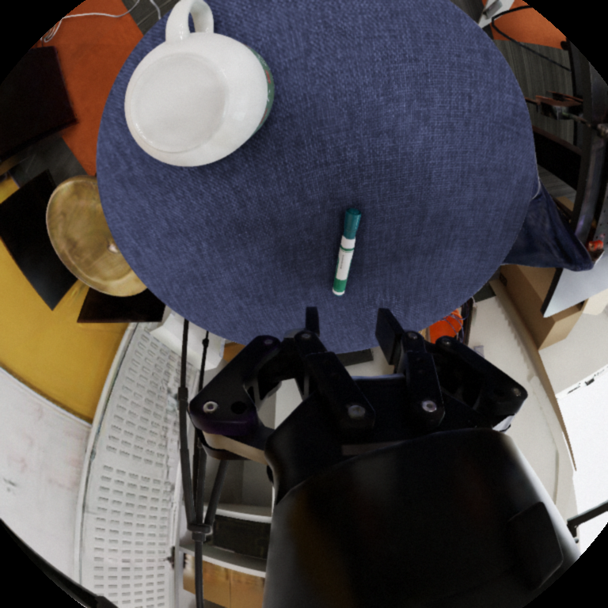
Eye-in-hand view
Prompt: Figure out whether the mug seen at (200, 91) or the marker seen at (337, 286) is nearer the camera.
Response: The mug

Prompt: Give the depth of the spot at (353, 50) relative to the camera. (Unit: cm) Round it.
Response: 15 centimeters

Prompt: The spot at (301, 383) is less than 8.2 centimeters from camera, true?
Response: No

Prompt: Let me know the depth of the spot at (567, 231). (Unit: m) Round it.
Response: 0.23 meters

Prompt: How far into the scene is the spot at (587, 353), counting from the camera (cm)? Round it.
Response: 80 centimeters

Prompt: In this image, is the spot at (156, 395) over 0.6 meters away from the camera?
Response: Yes

